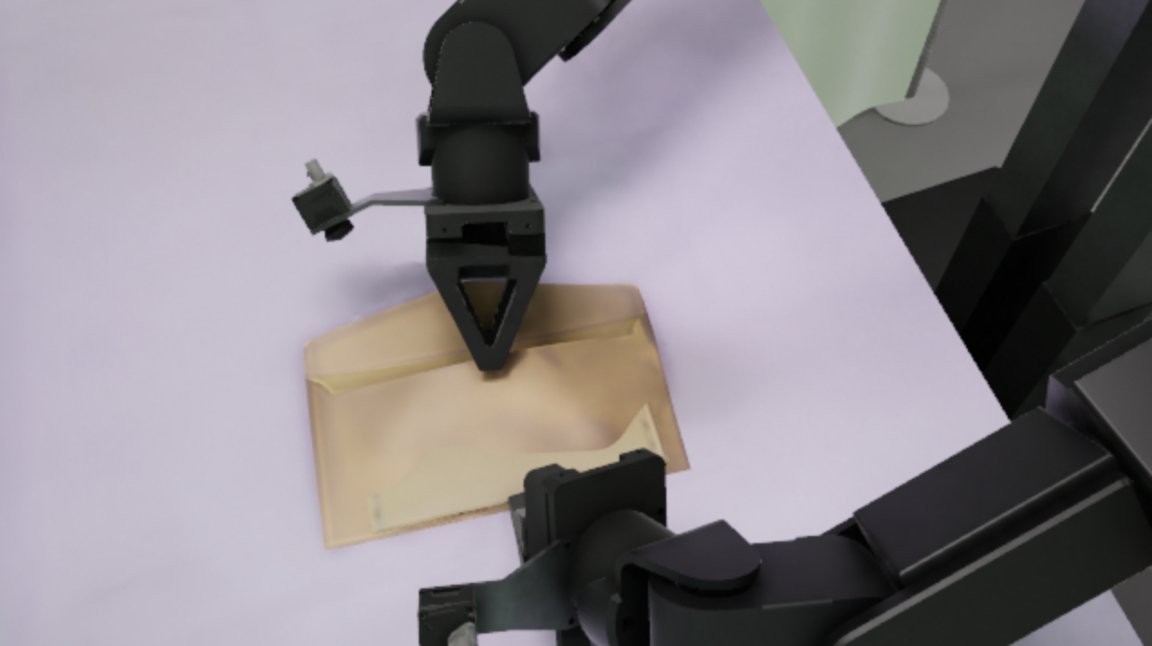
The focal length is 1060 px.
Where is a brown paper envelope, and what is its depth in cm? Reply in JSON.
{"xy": [356, 381], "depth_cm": 65.2}
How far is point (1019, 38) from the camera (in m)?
1.85
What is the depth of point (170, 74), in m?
0.79
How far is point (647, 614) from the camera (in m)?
0.48
